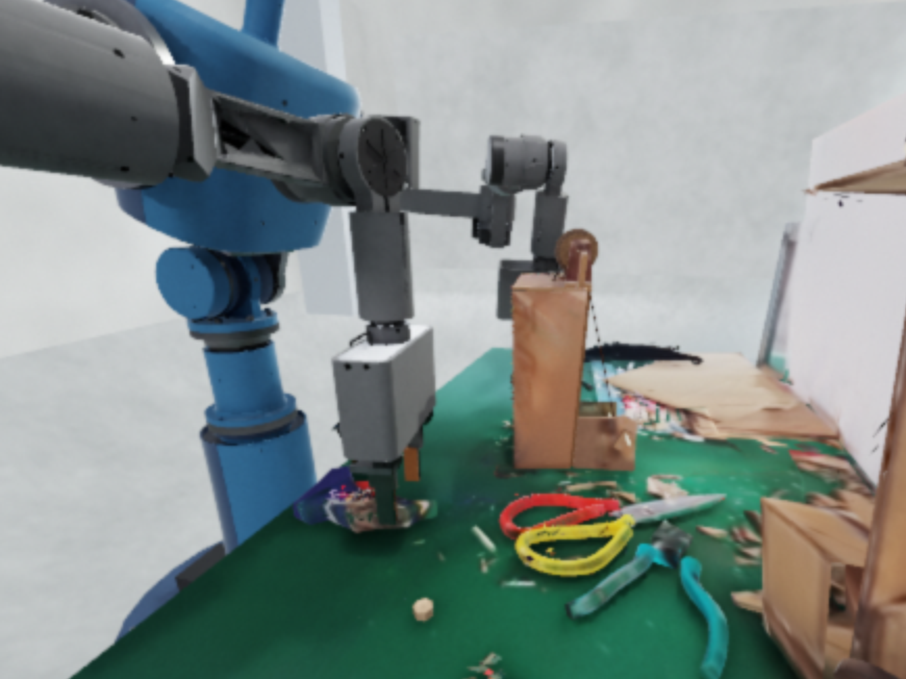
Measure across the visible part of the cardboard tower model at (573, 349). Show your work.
Real span ≈ 27.5 cm
Endpoints: (573, 229), (573, 468)
Span in pixels = 468 − 229 = 239 px
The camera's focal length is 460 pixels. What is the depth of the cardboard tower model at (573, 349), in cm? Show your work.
Distance from the camera = focal length × real span ÷ span in pixels = 460 × 27.5 ÷ 239 = 52.9 cm
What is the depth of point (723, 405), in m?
0.749
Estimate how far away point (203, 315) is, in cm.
64.2
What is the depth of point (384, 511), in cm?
41.7
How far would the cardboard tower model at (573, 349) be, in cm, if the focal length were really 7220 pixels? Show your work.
Distance from the camera = focal length × real span ÷ span in pixels = 7220 × 27.5 ÷ 239 = 830.8 cm
